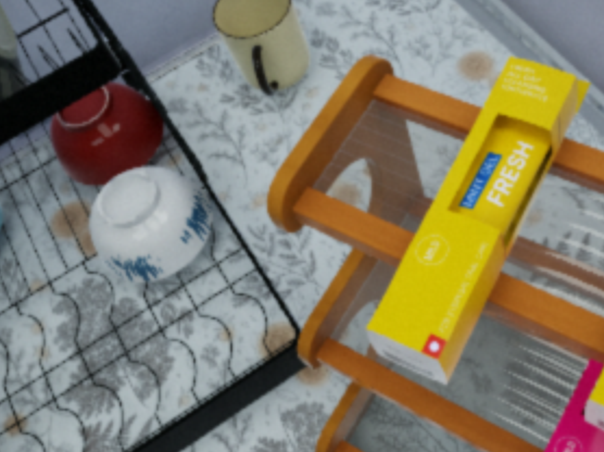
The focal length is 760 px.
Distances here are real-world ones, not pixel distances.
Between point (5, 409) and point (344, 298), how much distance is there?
39.4 cm

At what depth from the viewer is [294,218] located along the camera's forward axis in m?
0.41

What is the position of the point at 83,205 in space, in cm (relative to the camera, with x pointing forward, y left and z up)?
(79.9, 21.7, 2.1)

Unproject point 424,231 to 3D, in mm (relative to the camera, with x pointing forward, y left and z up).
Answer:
(334, -55, -2)

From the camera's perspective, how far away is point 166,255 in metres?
0.71

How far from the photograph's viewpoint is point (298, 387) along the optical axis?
0.66 meters

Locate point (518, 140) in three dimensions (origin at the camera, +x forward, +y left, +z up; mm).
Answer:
(356, -105, 42)

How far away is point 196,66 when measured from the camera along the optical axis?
2.905 ft

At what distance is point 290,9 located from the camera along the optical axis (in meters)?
0.76

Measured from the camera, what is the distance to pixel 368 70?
0.41 meters

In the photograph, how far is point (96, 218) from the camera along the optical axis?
0.72m

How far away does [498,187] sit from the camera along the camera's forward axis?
0.34 metres

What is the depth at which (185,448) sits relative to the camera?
66.6 cm
